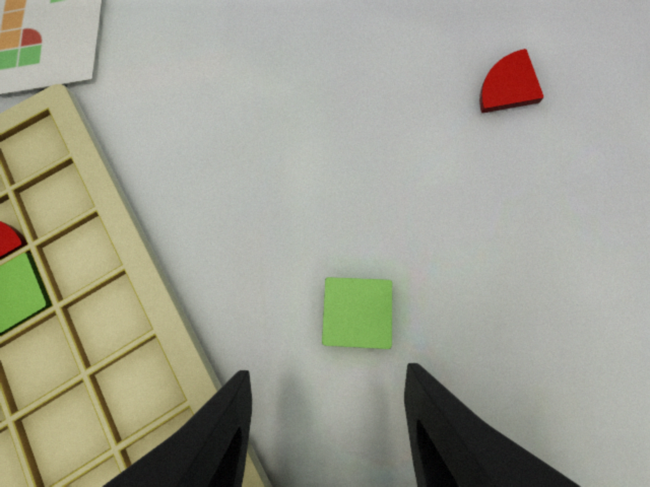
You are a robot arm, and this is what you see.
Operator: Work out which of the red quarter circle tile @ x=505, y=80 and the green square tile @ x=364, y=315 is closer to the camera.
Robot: the green square tile
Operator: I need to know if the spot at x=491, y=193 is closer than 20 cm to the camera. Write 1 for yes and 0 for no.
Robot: 1
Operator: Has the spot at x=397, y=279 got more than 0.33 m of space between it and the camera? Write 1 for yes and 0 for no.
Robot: 0
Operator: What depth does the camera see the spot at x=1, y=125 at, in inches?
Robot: 6.7 in
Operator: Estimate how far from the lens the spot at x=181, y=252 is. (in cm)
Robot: 15.7 cm
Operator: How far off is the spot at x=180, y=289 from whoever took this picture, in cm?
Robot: 15.3 cm
